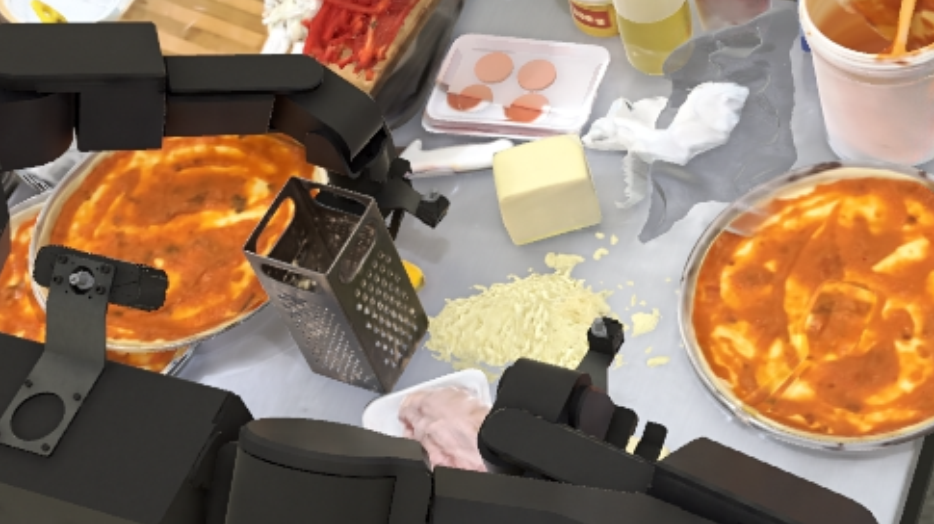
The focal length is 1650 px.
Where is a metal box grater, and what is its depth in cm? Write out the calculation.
Pixel: (295, 276)
Edges: (285, 185), (397, 381)
Size in the image = √((397 − 285)² + (381 − 185)²) = 226 px
True size ≈ 23.5 cm
Distance = focal length × true size / size in the image = 1650 × 23.5 / 226 = 171.6 cm
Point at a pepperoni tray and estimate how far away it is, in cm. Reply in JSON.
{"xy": [470, 89], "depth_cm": 190.1}
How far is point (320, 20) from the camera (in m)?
1.804
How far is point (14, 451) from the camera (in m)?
1.149
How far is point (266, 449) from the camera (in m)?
1.096
